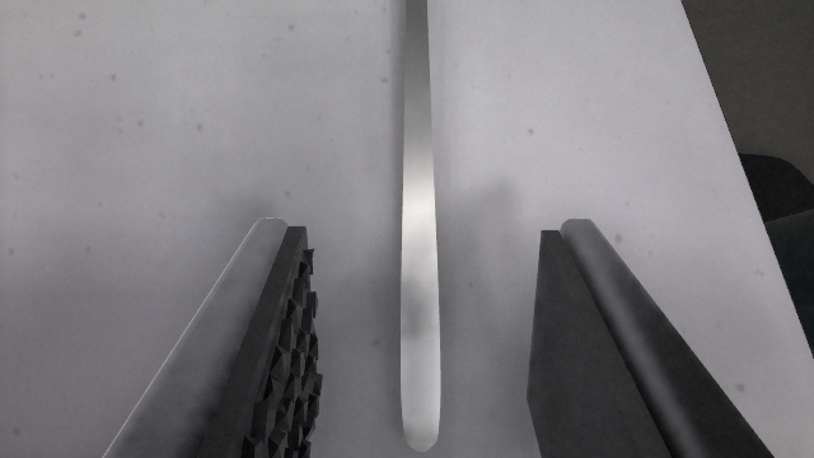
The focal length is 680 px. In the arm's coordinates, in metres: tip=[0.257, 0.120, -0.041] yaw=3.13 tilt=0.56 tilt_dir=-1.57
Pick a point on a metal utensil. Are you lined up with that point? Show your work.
Metal utensil: at (422, 374)
Spot straight below the gripper: (421, 316)
Error right in the image ≈ 0.001 m
Error up in the image ≈ -0.009 m
Image right, in the arm's axes = (cos(yaw), sin(yaw)) = (cos(3.13), sin(3.13)) = (-1.000, 0.012)
Image up, in the arm's axes = (-sin(yaw), cos(yaw)) = (-0.012, -1.000)
Move = error right · image right + error up · image up = 0.001 · (-1.000, 0.012) + (-0.009) · (-0.012, -1.000) = (-0.001, 0.009) m
New position = tip + move = (0.257, 0.120) + (-0.001, 0.009) = (0.256, 0.129) m
Length of the move = √((-0.001)² + 0.009²) = 0.009 m
Lined up (within 0.02 m)? 0.009 < 0.02, so yes
